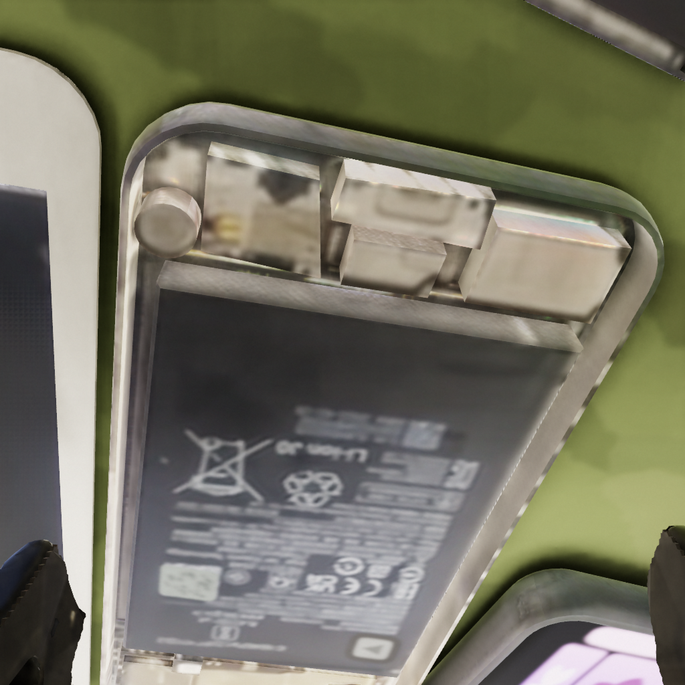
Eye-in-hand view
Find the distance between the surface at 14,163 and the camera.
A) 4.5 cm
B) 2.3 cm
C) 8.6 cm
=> C
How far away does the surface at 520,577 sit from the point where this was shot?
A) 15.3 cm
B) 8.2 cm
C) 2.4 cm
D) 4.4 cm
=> A
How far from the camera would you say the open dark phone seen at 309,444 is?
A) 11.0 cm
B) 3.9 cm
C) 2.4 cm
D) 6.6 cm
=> A
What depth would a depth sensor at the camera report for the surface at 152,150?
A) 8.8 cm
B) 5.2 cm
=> A
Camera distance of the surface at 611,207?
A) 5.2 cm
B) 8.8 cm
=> B
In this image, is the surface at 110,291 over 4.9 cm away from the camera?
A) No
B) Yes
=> B
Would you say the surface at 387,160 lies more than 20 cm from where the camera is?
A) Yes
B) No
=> B
